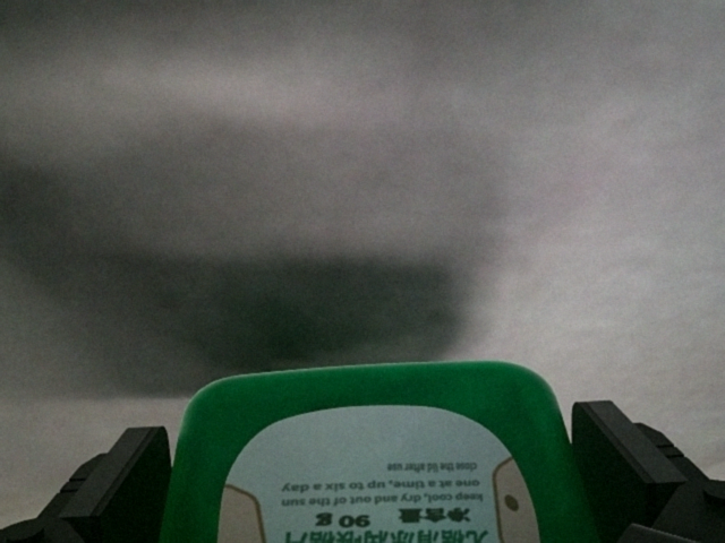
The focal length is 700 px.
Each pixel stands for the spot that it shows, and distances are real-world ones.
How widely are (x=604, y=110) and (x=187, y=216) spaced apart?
0.08 meters

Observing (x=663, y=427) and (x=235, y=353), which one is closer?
(x=235, y=353)

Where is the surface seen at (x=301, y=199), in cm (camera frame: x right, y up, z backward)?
(-1.2, 1.4, -13.4)

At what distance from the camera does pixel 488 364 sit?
13.6cm

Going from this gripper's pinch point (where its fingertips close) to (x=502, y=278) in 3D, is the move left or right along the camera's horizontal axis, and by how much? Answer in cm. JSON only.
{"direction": "right", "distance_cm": 3.0}

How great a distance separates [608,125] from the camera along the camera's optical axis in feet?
0.43

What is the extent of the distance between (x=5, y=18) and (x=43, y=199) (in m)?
0.04

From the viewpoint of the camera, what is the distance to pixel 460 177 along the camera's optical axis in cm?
13.5

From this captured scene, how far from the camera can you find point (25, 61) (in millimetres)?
105

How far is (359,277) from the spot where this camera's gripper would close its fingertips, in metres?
0.04

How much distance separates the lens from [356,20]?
0.11 m

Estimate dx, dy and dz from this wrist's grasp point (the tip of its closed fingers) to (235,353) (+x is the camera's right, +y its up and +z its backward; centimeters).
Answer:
(-3.3, 1.8, -2.0)

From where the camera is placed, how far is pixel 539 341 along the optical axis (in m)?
0.18

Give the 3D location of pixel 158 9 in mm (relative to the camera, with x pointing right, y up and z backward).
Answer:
(-30, 38, -102)

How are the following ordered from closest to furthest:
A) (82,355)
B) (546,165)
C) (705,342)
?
(546,165)
(82,355)
(705,342)

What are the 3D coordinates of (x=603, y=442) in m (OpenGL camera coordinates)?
(0.043, -0.031, -0.126)

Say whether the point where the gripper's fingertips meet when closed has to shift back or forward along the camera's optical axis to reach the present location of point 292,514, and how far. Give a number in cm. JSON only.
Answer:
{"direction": "back", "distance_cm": 3.1}

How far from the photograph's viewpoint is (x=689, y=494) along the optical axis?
0.332ft

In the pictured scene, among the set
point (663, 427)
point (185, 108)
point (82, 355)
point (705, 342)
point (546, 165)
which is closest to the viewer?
point (185, 108)

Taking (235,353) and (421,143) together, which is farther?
(235,353)

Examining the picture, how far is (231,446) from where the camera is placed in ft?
0.42

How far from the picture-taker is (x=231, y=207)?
13.4 cm

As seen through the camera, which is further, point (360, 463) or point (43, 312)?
point (43, 312)

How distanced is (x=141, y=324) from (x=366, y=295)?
0.05 metres

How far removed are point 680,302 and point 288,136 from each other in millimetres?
114

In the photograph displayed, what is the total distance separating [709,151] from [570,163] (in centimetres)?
2.9

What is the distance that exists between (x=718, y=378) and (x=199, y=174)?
171mm
